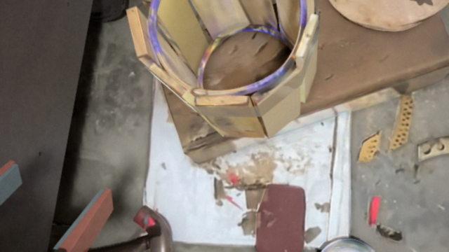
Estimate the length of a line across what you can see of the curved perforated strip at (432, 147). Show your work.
Real span ≈ 2.4 cm
Edges: (430, 139), (435, 155)
Span in pixels = √((435 - 430)² + (155 - 139)²) = 17 px
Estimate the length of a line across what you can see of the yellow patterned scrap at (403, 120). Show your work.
Real span ≈ 7.5 cm
Edges: (398, 146), (408, 96)
Span in pixels = √((408 - 398)² + (146 - 96)²) = 51 px
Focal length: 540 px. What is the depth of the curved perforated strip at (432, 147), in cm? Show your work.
Depth = focal length × real span / span in pixels = 540 × 2.4 / 17 = 76.2 cm
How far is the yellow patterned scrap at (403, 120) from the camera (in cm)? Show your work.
Depth = focal length × real span / span in pixels = 540 × 7.5 / 51 = 79.4 cm
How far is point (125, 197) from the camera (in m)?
0.818
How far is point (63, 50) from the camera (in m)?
0.600
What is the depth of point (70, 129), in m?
0.857
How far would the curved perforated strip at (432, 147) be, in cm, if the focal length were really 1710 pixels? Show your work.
Depth = focal length × real span / span in pixels = 1710 × 2.4 / 17 = 241.4 cm
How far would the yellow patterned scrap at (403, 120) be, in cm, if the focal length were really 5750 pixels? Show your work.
Depth = focal length × real span / span in pixels = 5750 × 7.5 / 51 = 845.6 cm
